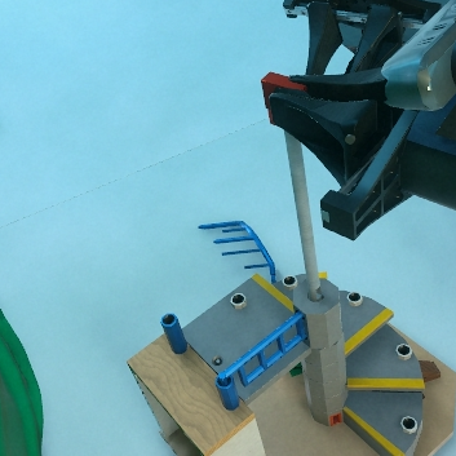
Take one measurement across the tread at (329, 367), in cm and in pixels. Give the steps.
Real size ≈ 3.8 cm
Edges: (306, 373), (345, 363)
Apparent size = √((345 - 306)² + (373 - 363)²) = 40 px
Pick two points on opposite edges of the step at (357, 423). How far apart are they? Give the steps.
Real size ≈ 10.1 cm
Edges: (319, 423), (422, 423)
Apparent size = 422 - 319 = 103 px
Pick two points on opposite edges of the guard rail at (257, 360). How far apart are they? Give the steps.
Real size ≈ 8.5 cm
Edges: (224, 386), (303, 324)
Apparent size = √((303 - 224)² + (386 - 324)²) = 100 px
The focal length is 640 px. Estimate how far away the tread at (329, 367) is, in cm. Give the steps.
Depth = focal length × real size / apparent size = 640 × 3.8 / 40 = 60.8 cm
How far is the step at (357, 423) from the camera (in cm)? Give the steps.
Depth = focal length × real size / apparent size = 640 × 10.1 / 103 = 62.8 cm
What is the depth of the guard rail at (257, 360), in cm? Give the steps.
Depth = focal length × real size / apparent size = 640 × 8.5 / 100 = 54.4 cm
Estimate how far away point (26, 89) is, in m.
1.287
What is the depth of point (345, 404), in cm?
63.8
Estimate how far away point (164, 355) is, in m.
0.586
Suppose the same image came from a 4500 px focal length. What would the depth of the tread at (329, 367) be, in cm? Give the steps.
Depth = focal length × real size / apparent size = 4500 × 3.8 / 40 = 427.5 cm
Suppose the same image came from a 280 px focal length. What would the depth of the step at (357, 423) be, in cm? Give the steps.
Depth = focal length × real size / apparent size = 280 × 10.1 / 103 = 27.5 cm
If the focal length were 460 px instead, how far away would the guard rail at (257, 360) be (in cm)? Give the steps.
Depth = focal length × real size / apparent size = 460 × 8.5 / 100 = 39.1 cm
